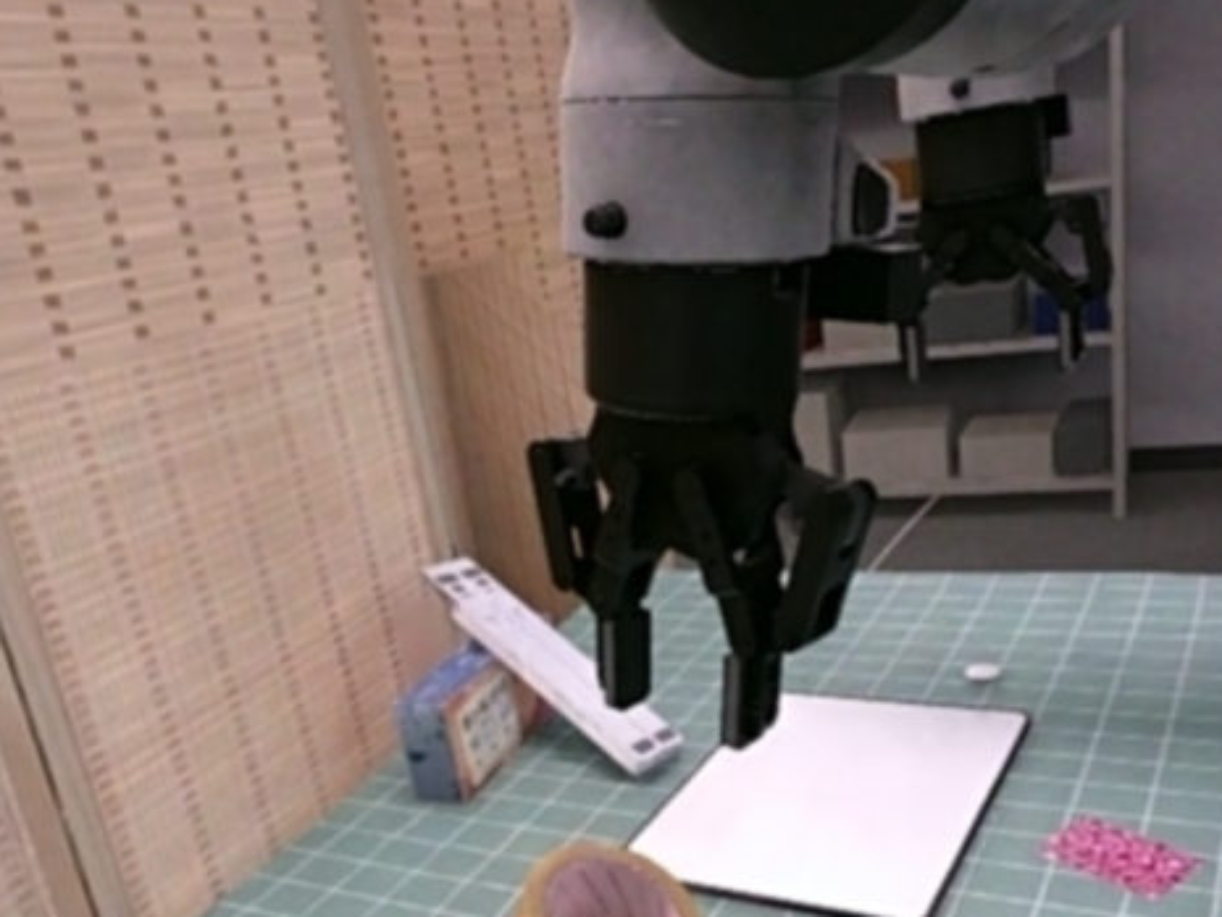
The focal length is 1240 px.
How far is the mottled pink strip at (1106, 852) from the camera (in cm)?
76.8
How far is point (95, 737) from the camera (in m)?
0.834
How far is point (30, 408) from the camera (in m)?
0.783
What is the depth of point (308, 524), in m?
1.024
